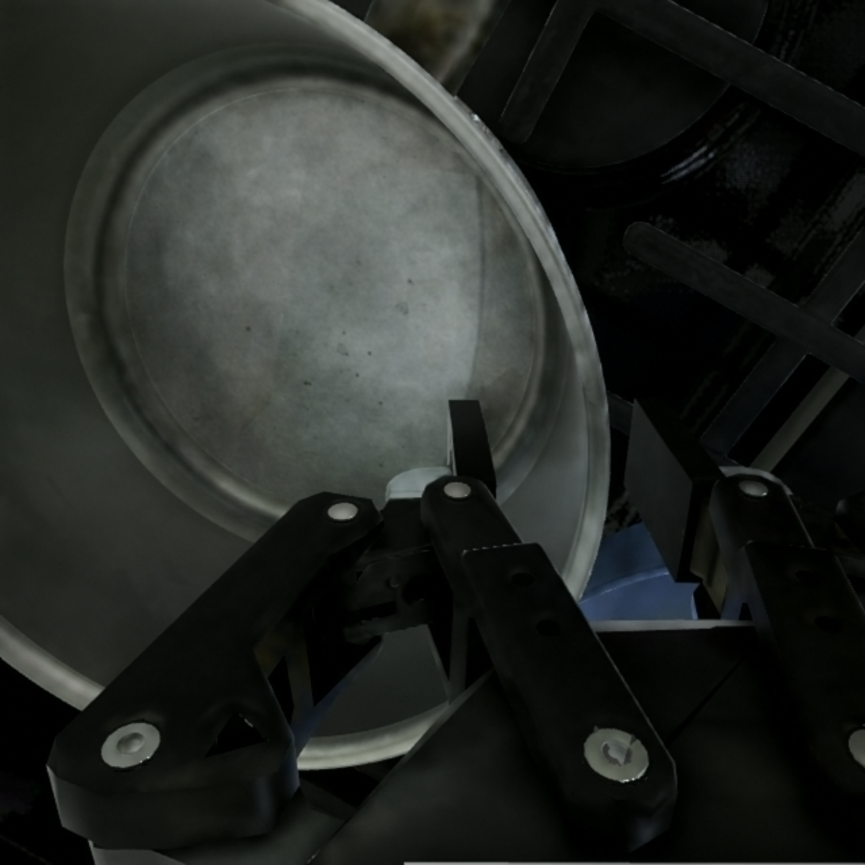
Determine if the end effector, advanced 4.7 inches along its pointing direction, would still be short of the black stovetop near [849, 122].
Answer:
no
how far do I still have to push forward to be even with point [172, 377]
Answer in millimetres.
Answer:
Looks like 105 millimetres.
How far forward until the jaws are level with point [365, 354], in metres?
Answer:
Close to 0.086 metres.
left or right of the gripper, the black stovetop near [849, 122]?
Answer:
Right.
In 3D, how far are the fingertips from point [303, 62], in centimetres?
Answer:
Approximately 13.0 centimetres.
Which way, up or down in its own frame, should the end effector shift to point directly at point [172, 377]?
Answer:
In the gripper's own frame, pointing straight at point [172, 377] requires the gripper to move down.
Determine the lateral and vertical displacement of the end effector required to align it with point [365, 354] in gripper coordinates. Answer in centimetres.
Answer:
Move the gripper 4.6 centimetres to the left and 1.1 centimetres down.
